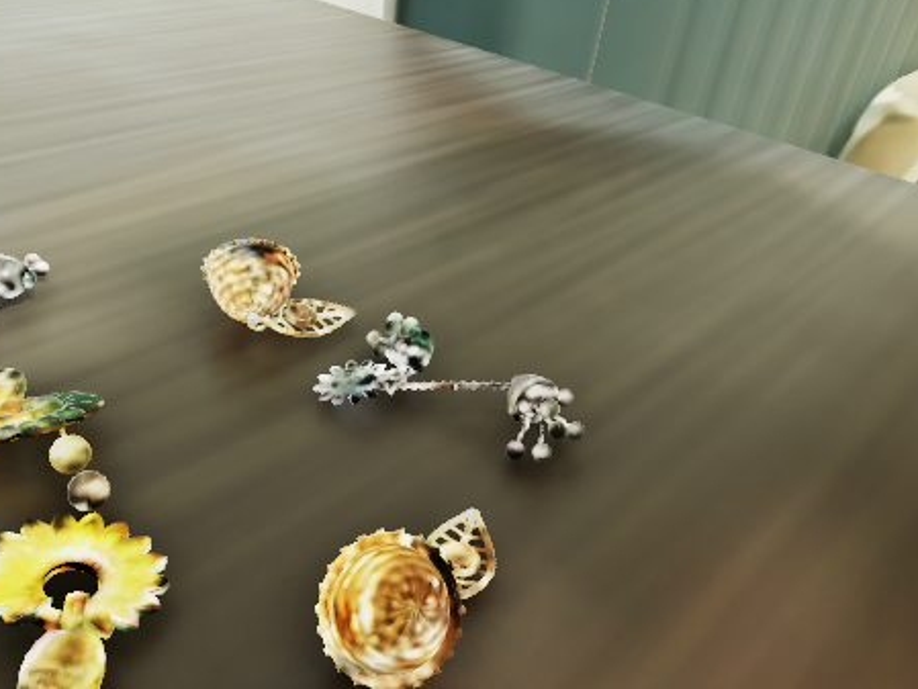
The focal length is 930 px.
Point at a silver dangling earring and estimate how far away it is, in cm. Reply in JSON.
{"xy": [534, 403], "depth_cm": 18.0}
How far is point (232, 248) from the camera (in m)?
0.198
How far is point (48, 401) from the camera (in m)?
0.162
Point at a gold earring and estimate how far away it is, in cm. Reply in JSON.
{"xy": [383, 595], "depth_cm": 13.4}
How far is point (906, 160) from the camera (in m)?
1.011
